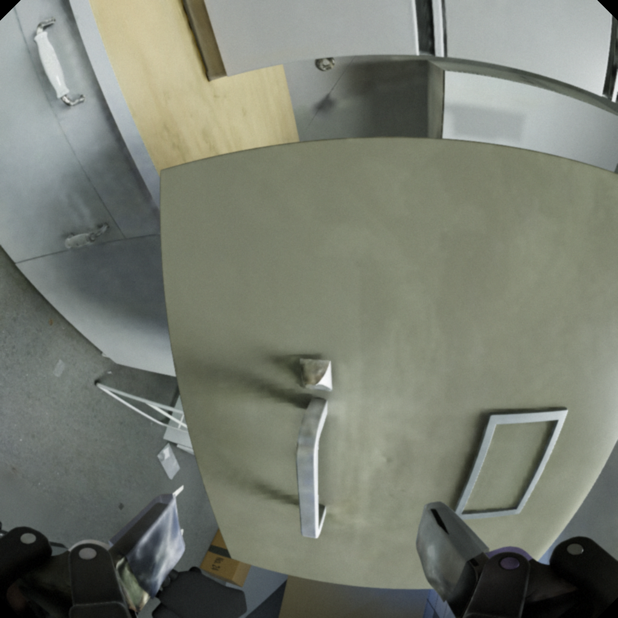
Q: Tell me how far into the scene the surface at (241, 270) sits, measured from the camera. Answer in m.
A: It's 0.141 m away.
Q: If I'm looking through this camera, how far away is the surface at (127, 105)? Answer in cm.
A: It's 21.6 cm away.
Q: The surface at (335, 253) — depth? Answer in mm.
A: 128 mm, roughly.
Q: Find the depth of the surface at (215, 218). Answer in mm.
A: Close to 139 mm.
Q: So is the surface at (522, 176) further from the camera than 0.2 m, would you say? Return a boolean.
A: False
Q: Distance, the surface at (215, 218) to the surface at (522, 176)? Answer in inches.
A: 6.0 in
